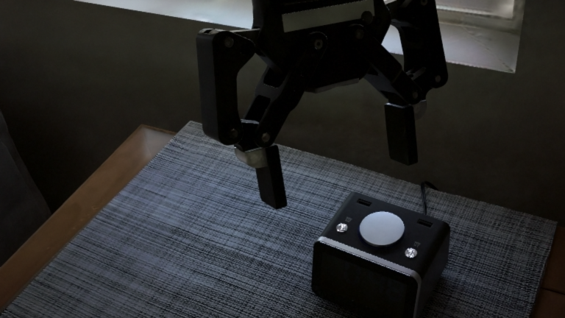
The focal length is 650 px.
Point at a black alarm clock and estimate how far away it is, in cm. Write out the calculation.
Location: (395, 274)
Endpoints: (316, 239), (438, 280)
Apparent size = sqrt((438 - 316)^2 + (280 - 239)^2) = 129 px
Actual size ≈ 11.2 cm
Distance = focal length * actual size / apparent size = 650 * 11.2 / 129 = 56.4 cm
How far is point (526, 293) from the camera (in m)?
0.579
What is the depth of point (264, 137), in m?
0.351
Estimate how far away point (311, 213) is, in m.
0.681
